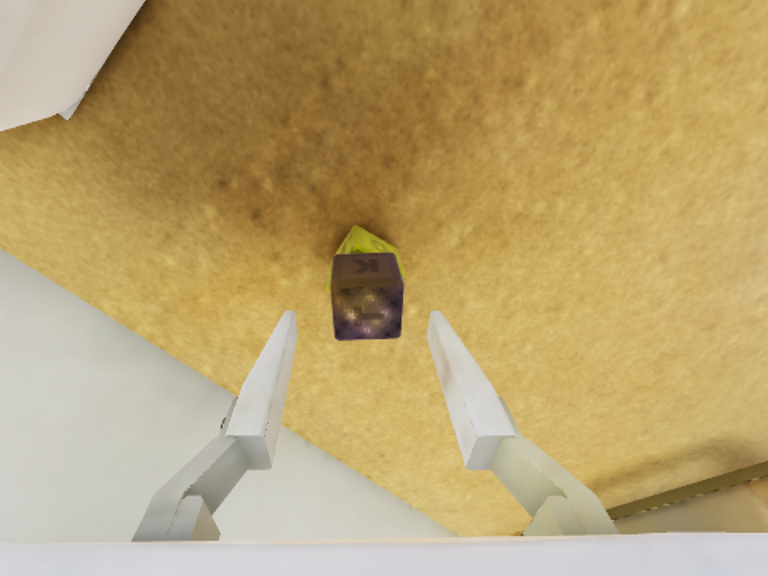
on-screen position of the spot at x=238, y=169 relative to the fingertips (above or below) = Above
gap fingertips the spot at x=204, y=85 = 153 mm
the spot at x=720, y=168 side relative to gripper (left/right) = Right
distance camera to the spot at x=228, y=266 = 228 mm
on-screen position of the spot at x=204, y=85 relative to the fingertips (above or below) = Above
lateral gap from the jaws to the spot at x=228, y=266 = 94 mm to the left
